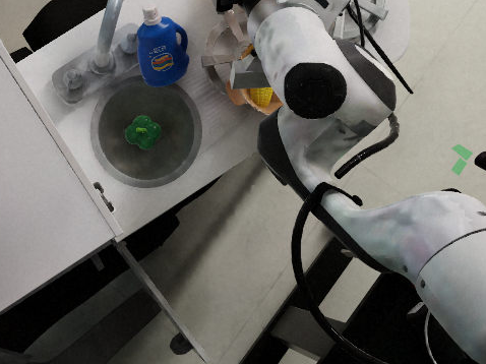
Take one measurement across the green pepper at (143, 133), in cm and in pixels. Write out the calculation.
Real size ≈ 4.4 cm
Edges: (131, 124), (154, 142)
Size in pixels = √((154 - 131)² + (142 - 124)²) = 29 px
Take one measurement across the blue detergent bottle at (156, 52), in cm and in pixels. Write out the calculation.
Real size ≈ 7.5 cm
Edges: (137, 54), (187, 49)
Size in pixels = √((187 - 137)² + (54 - 49)²) = 50 px
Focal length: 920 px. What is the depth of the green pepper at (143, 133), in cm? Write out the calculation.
Depth = focal length × real size / size in pixels = 920 × 4.4 / 29 = 139.6 cm
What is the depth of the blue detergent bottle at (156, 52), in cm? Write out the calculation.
Depth = focal length × real size / size in pixels = 920 × 7.5 / 50 = 138.0 cm
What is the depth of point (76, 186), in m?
0.953
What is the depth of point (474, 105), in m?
2.294
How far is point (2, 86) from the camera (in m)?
0.963
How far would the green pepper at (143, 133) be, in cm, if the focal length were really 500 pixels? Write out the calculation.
Depth = focal length × real size / size in pixels = 500 × 4.4 / 29 = 75.9 cm
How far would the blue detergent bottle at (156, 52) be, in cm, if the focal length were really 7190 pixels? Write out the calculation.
Depth = focal length × real size / size in pixels = 7190 × 7.5 / 50 = 1078.5 cm
